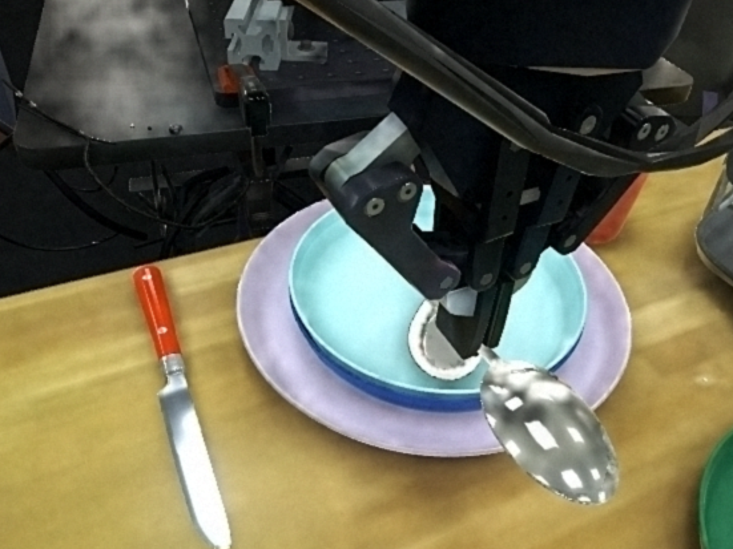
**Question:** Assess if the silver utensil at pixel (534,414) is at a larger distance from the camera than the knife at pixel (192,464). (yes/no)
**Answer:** No.

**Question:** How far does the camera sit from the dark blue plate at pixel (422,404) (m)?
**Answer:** 0.344 m.

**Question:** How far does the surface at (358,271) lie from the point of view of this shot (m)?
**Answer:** 0.429 m.

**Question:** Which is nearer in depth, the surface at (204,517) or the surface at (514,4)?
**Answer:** The surface at (514,4).

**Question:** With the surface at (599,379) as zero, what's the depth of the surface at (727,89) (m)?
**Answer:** 0.779 m.

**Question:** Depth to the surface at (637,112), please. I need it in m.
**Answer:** 0.208 m.

